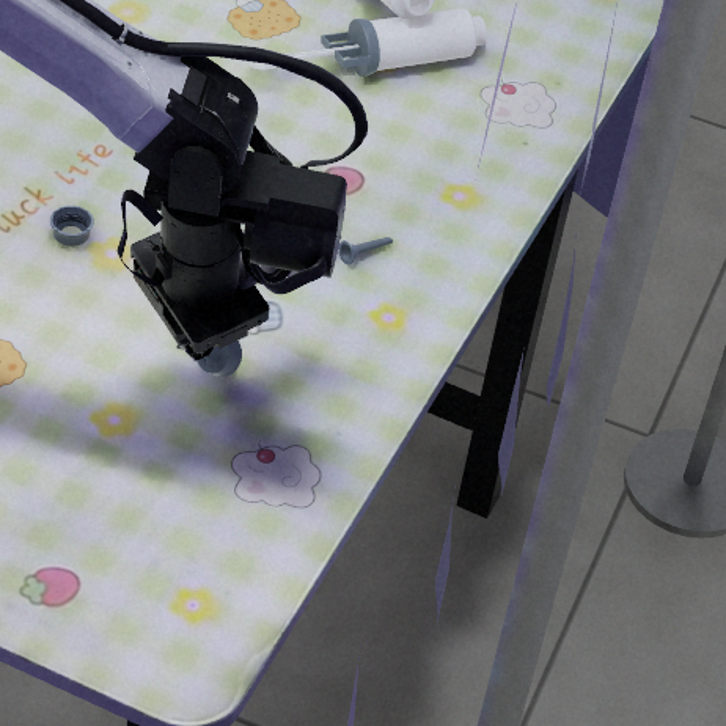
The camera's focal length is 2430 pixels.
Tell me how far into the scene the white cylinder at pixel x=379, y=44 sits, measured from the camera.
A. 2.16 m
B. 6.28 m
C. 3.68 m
A
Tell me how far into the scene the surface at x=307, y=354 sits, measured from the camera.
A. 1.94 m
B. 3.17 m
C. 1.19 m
A
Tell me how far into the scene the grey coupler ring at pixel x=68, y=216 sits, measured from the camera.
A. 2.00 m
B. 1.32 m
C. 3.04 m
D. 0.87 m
A
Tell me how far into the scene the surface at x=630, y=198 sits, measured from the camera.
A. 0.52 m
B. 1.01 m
B
